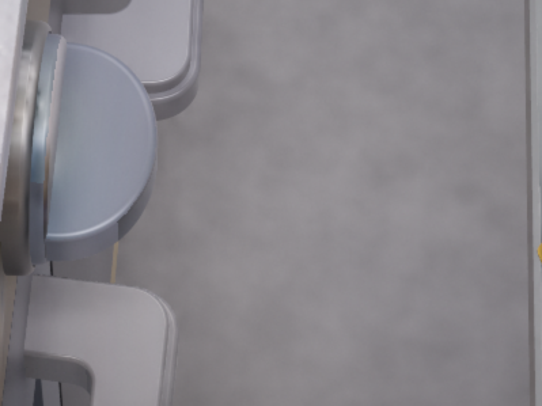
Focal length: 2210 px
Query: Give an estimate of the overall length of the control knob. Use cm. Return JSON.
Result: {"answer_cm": 4.6}
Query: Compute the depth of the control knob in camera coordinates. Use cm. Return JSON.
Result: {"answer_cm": 47.6}
